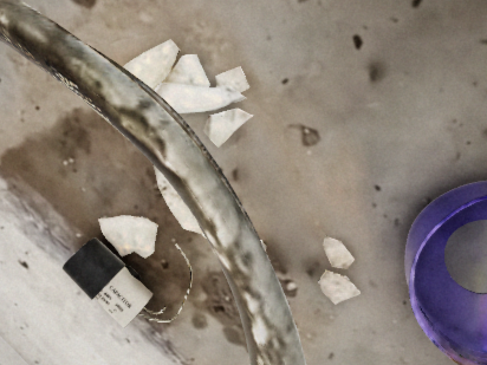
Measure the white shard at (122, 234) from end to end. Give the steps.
True size ≈ 3.9 cm
Edges: (102, 233), (154, 238)
Size in pixels = √((154 − 102)² + (238 − 233)²) = 52 px
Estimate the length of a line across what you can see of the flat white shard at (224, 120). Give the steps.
True size ≈ 2.7 cm
Edges: (208, 136), (238, 108)
Size in pixels = √((238 − 208)² + (136 − 108)²) = 41 px
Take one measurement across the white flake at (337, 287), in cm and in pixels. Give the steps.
True size ≈ 2.4 cm
Edges: (322, 272), (348, 298)
Size in pixels = √((348 − 322)² + (298 − 272)²) = 37 px
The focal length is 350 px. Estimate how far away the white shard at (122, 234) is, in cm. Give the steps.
Depth = focal length × true size / size in pixels = 350 × 3.9 / 52 = 26.2 cm
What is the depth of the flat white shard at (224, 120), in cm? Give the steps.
Depth = focal length × true size / size in pixels = 350 × 2.7 / 41 = 23.0 cm
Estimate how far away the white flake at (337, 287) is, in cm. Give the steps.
Depth = focal length × true size / size in pixels = 350 × 2.4 / 37 = 22.7 cm
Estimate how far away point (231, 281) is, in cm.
7.6
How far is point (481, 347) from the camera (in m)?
0.204
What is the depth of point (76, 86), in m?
0.071
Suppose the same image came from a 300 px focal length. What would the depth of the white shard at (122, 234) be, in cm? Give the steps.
Depth = focal length × true size / size in pixels = 300 × 3.9 / 52 = 22.5 cm
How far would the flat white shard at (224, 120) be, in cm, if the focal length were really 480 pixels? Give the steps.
Depth = focal length × true size / size in pixels = 480 × 2.7 / 41 = 31.6 cm
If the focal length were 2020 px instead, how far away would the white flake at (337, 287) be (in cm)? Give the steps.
Depth = focal length × true size / size in pixels = 2020 × 2.4 / 37 = 131.0 cm
